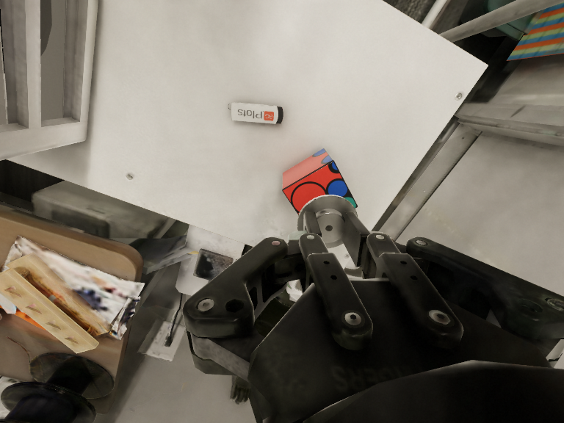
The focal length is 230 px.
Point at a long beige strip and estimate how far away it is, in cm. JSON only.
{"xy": [44, 305], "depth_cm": 42.4}
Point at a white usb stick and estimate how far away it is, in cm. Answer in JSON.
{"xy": [269, 112], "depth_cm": 23.9}
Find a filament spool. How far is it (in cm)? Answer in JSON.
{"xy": [54, 368], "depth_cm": 58.4}
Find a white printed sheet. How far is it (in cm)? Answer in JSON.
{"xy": [84, 279], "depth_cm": 45.0}
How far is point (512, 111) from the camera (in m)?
0.751
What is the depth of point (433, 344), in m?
0.065
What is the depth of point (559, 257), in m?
0.619
